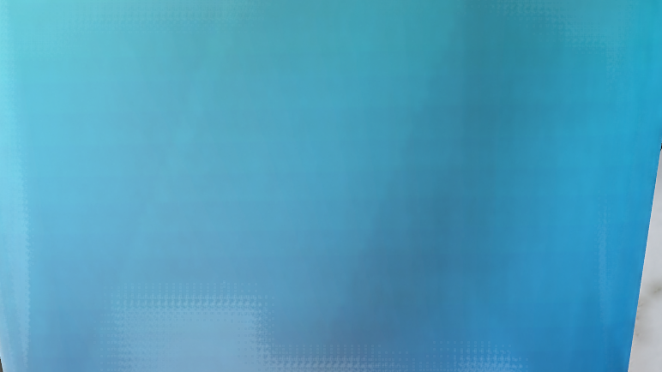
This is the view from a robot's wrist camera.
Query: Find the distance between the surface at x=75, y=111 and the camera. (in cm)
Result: Approximately 9.1 cm
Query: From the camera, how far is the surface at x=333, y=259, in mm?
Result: Approximately 99 mm
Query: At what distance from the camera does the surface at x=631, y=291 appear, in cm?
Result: Approximately 10.2 cm
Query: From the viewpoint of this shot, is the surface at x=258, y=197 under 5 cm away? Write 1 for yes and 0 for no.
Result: 0
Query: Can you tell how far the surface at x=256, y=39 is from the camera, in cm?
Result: Approximately 8.8 cm
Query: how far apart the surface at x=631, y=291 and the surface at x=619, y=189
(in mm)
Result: Approximately 13 mm
